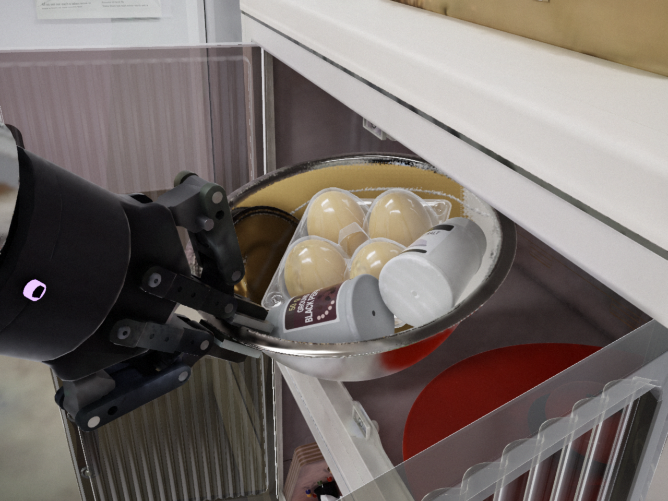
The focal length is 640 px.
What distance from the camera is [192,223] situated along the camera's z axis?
0.292 meters

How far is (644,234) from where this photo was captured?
0.155 meters

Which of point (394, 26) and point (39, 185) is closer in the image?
point (39, 185)

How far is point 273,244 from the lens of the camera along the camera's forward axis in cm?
44.6

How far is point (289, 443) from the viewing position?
2.329ft

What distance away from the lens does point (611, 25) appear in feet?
0.836

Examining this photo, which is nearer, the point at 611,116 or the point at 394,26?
the point at 611,116

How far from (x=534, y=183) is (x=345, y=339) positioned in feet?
0.555

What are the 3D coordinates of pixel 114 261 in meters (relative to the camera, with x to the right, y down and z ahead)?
(-0.081, 0.004, 0.237)

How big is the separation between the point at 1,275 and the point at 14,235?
0.046 ft

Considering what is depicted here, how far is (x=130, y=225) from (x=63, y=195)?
4.1 centimetres

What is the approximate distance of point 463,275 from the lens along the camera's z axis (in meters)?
0.348

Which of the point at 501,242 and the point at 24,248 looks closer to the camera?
the point at 24,248

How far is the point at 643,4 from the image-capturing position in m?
0.240

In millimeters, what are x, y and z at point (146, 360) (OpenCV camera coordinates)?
(-94, 55, 324)

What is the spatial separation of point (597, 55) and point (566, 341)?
1.179 ft

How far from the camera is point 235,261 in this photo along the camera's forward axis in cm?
31.6
